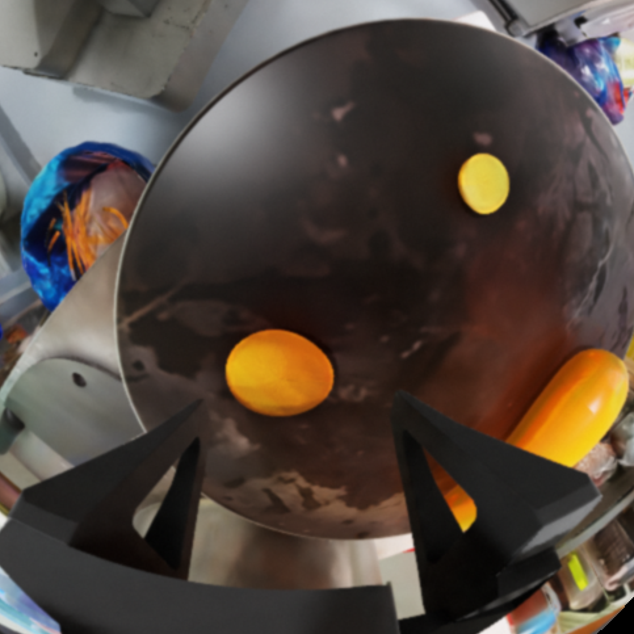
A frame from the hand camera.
Operator: What is the depth value of the whole orange carrot @ (566, 420), in mm? Reply in plain English.
Robot: It's about 128 mm away.
Operator: depth check: the point at (238, 443) vs the point at (298, 43), which is farther
Reply in plain English.
Robot: Probably the point at (238, 443).
Operator: How far is the point at (391, 197) located from the whole orange carrot @ (566, 420), in mm? Reply in plain English.
Robot: About 152 mm.
Operator: Which has the larger depth value, the point at (175, 335) or the point at (355, 181)? Reply in plain English.
Robot: The point at (175, 335).
Operator: i need the depth for the point at (130, 362)
Report lengths in mm. Reply in plain English.
Robot: 133 mm from the camera.
Operator: The point at (162, 432) and the point at (175, 335): distance, in mm? Reply in plain English.
Robot: Best guess: 61 mm.
Operator: Is it the point at (391, 197) or the point at (162, 432) that's closer to the camera? Reply in plain English.
Robot: The closer one is the point at (162, 432).
Operator: If I drew a straight line from the point at (355, 181) to the point at (238, 443), how long would it be, in mm? Reply in plain English.
Robot: Estimated: 142 mm.
